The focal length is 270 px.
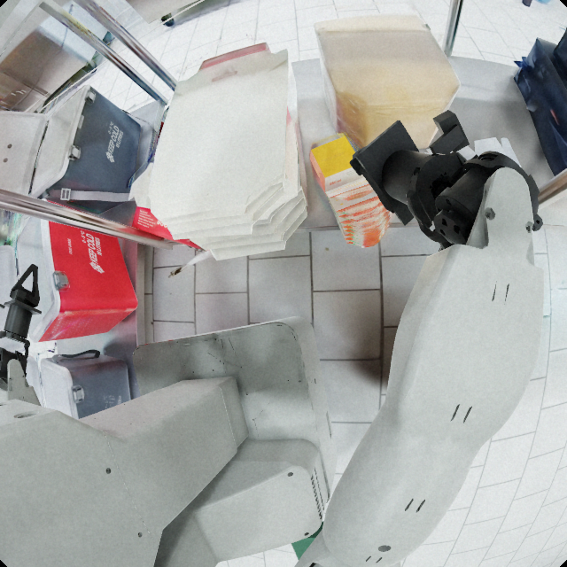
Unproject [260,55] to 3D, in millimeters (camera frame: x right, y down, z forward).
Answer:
(-53, -515, 464)

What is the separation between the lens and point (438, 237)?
19.1cm

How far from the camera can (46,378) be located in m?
0.607

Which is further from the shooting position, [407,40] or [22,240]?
[22,240]

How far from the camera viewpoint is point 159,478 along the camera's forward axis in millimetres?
284

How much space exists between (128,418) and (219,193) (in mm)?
404

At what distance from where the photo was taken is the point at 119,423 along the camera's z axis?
0.320 metres

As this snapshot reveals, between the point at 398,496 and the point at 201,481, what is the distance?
1.197 ft

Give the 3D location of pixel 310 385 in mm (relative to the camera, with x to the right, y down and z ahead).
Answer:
(59, 224, 568)

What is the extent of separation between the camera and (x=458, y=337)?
0.420 feet

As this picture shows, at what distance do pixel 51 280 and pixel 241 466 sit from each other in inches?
23.95

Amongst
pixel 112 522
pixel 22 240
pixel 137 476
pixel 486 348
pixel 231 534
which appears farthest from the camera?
pixel 22 240

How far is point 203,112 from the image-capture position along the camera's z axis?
47.6 cm

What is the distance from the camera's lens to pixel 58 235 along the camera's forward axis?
0.561m

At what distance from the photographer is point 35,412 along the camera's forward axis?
0.185m

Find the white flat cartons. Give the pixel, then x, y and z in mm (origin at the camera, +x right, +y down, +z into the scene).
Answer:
(264, 228), at (-40, -115, 559)

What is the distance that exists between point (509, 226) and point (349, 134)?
0.575 meters

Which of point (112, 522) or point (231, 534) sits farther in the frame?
point (231, 534)
